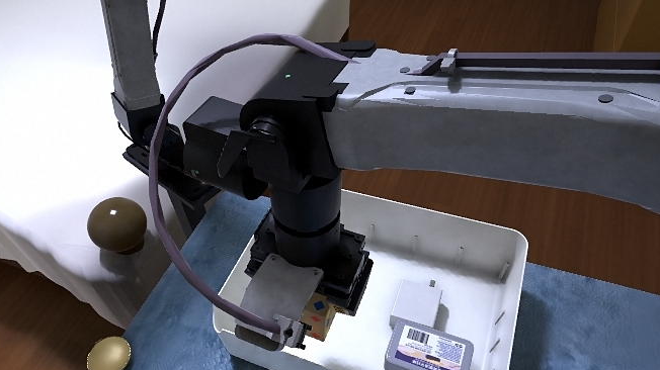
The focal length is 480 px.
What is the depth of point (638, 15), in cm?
148.4
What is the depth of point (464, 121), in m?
0.238
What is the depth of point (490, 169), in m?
0.250
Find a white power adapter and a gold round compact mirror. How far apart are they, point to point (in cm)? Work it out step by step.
White power adapter: at (408, 302), depth: about 60.1 cm
Gold round compact mirror: at (102, 358), depth: about 61.2 cm
Gap across the image: about 39.3 cm
Depth gap = 61.2 - 60.1 = 1.1 cm
Total distance = sqrt(gap across the image^2 + depth gap^2) = sqrt(39.3^2 + 1.1^2) = 39.3 cm
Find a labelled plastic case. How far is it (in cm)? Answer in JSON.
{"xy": [432, 361], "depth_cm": 54.4}
